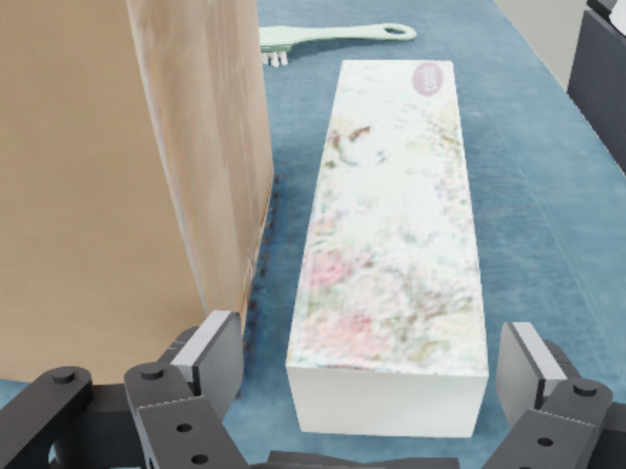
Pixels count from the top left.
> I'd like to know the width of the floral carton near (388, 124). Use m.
0.058m.
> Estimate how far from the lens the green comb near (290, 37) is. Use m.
0.373m.
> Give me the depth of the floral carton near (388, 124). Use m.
0.243m.
